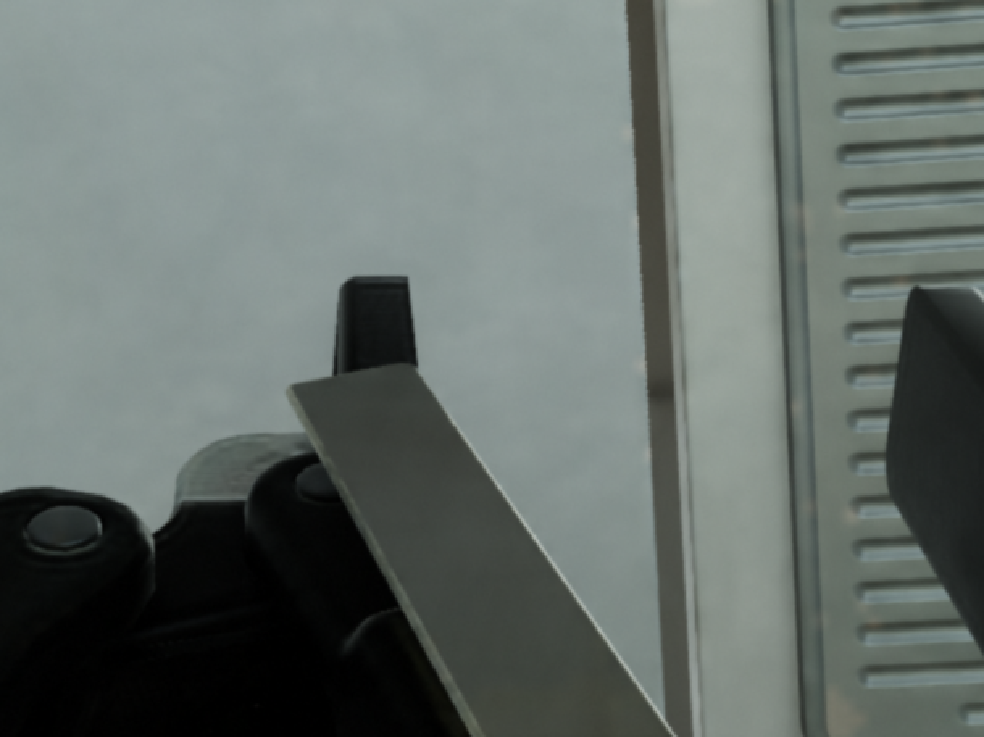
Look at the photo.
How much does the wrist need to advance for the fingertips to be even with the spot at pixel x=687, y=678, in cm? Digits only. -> 14.2
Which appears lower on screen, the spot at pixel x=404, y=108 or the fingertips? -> The fingertips.
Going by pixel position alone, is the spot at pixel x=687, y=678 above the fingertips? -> No.
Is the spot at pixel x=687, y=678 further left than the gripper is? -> No.
